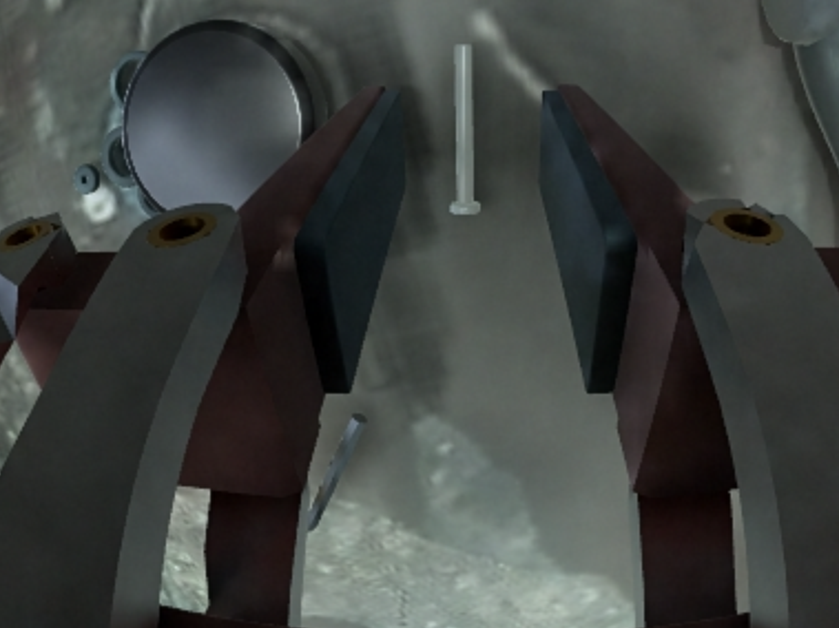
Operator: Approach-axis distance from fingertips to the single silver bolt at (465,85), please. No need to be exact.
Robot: Still 2 centimetres.
